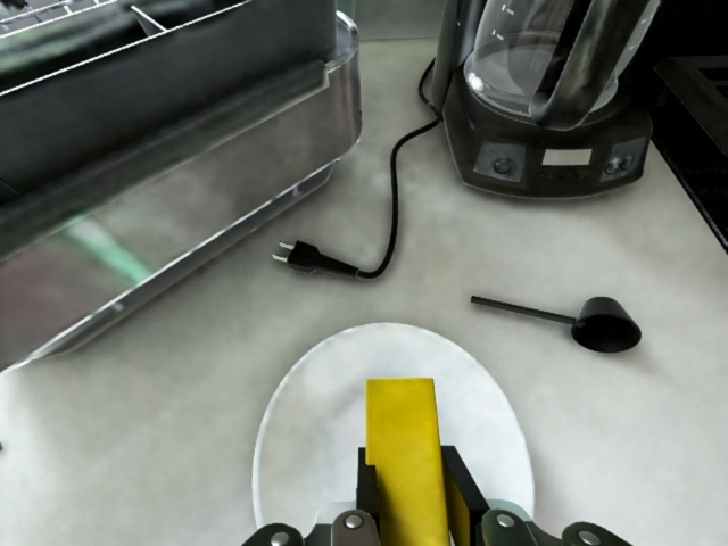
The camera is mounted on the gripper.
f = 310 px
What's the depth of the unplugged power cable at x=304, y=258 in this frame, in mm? Around 239 millimeters.
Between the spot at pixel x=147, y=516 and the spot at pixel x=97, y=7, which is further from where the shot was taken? The spot at pixel x=147, y=516.
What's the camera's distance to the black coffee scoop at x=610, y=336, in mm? Around 210 millimeters.
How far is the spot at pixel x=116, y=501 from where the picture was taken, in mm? Around 179 millimeters.
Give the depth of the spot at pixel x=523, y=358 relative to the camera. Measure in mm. Around 211 millimeters.
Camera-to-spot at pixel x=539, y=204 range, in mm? Around 276 millimeters.
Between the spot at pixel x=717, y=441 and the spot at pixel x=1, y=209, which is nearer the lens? The spot at pixel x=1, y=209.
